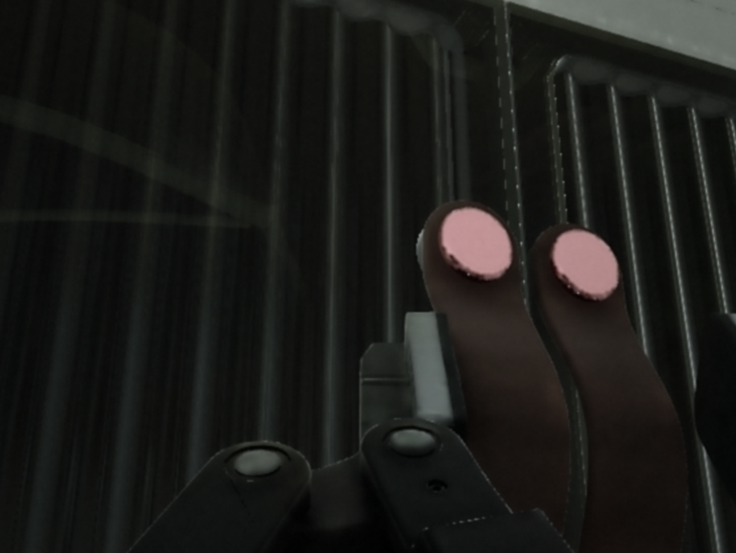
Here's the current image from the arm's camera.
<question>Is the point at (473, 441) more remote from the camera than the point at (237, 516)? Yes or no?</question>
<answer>Yes.</answer>
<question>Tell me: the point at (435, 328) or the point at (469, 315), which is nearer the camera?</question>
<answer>The point at (435, 328).</answer>
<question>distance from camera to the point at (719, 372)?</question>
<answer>156 mm.</answer>
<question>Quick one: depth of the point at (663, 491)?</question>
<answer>174 mm.</answer>
